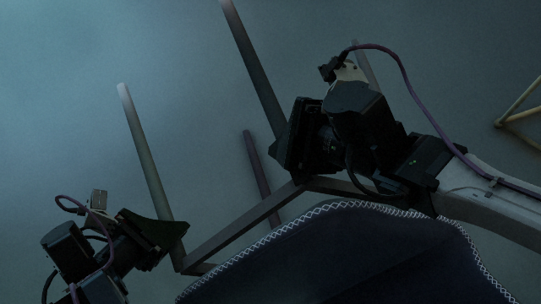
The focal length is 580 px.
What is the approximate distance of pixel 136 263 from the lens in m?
0.932

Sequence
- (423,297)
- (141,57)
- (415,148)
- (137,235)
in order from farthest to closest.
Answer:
1. (141,57)
2. (423,297)
3. (137,235)
4. (415,148)

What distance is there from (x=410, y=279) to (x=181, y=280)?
48.2cm

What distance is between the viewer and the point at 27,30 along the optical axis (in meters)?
1.496

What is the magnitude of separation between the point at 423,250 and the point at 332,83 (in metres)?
0.420

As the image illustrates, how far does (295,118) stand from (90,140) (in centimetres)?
76.2

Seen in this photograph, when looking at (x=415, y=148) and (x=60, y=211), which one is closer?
(x=415, y=148)

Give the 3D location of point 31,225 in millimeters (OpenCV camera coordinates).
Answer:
(-531, 163, 1287)

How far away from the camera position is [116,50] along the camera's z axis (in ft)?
4.849

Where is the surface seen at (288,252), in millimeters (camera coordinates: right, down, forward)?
(26, 145, 832)

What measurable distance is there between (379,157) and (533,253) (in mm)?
812

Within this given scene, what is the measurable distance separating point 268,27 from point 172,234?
73.7cm

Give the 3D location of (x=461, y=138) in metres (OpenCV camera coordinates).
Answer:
(0.461, -0.034, 1.399)

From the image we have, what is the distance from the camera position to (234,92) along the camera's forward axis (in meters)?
1.436

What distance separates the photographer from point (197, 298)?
3.033ft

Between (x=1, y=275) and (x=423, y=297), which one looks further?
(x=1, y=275)

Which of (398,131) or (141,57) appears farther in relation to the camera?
(141,57)

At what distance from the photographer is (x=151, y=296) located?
4.033 ft

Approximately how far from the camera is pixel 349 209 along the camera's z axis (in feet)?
2.560

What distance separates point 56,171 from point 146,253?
525 millimetres

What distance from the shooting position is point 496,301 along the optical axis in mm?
950

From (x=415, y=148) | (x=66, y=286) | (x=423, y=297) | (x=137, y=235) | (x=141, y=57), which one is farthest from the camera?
(x=141, y=57)

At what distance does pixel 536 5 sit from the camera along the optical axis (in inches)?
61.69
